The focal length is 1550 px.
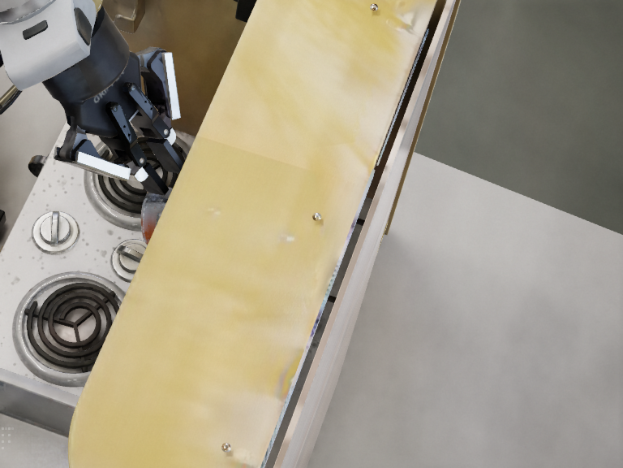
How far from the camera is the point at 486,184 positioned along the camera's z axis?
2486 mm

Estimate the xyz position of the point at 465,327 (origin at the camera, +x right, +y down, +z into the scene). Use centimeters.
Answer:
(23.5, 14.2, 236.4)

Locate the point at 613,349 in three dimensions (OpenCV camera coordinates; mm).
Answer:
(464, 177, 2372)

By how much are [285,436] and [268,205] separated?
20.5cm

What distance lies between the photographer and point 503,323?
237.3 centimetres

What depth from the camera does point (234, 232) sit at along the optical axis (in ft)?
4.228

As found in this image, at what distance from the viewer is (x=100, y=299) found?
1.690 m

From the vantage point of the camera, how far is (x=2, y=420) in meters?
1.704

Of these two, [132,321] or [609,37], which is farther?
[609,37]

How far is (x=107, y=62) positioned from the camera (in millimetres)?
1218

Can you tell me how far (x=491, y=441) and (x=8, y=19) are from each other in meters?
1.302

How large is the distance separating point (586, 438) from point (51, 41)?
4.510ft

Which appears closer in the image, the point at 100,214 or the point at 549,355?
the point at 100,214

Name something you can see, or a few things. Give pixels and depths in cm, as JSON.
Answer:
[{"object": "stove knob", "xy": [56, 225], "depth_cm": 172.3}]

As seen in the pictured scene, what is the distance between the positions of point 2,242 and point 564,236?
34.59 inches

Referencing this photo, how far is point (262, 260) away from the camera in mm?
1279

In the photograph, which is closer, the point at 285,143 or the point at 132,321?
the point at 132,321

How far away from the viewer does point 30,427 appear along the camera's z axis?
170.3cm
